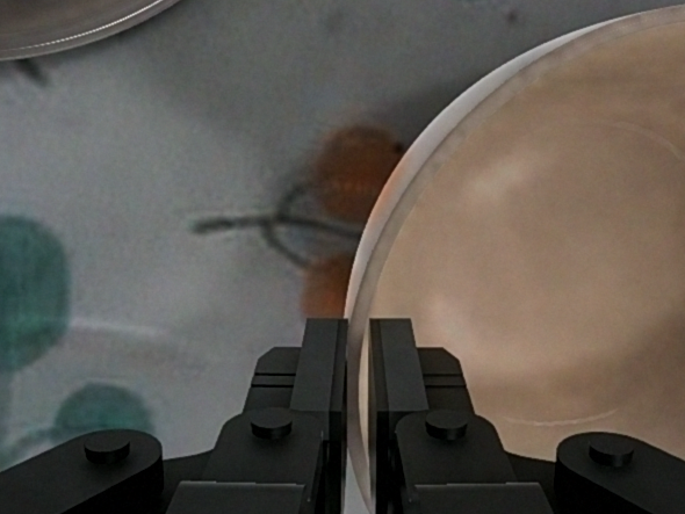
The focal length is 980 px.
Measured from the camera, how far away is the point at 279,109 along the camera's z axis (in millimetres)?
207

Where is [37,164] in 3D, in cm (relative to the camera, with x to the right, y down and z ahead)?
(-6.2, -1.9, 20.0)

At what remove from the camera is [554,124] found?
200mm

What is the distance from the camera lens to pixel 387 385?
0.131m

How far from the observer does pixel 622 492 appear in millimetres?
103

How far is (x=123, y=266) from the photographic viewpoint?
21.0cm

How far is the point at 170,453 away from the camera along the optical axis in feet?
0.738

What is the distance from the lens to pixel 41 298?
0.208m

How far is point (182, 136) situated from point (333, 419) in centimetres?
9.8

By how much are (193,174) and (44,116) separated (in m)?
0.032

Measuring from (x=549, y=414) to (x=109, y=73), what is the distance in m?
0.121

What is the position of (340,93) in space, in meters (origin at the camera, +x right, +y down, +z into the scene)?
(0.000, -0.035, 0.209)

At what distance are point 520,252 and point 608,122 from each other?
1.29 inches

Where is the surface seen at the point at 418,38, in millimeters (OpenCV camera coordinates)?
(16, -47, 209)

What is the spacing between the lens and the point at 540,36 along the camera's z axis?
0.214 m

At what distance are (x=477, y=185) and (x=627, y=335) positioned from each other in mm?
52

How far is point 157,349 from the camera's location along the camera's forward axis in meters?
0.217
